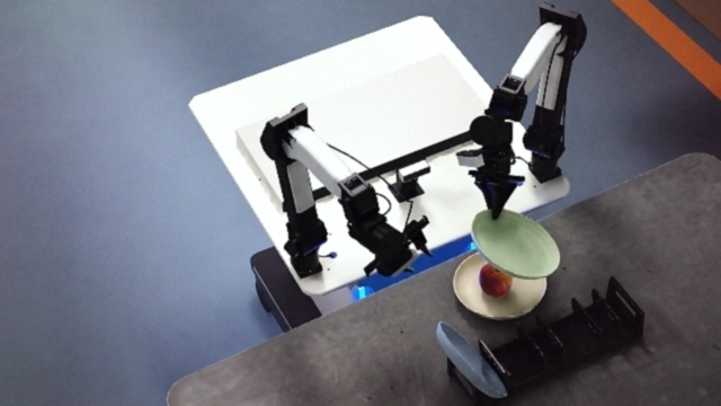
### Distance, the black plate rack at <548, 351> to the blue plate at <477, 364>?
0.15 m.

### Distance, point <265, 382> to the green plate at <516, 257>?
0.58 m.

### Distance, point <276, 362> to point <447, 231>?
0.51 m.

### Distance, point <255, 117> to point <681, 283>?
1.10 m.

### Distance, point <372, 130> to point <479, 204>?
0.33 m.

### Work out how far the green plate at <516, 257> is from the camera's viewpoint.
3.21 m.

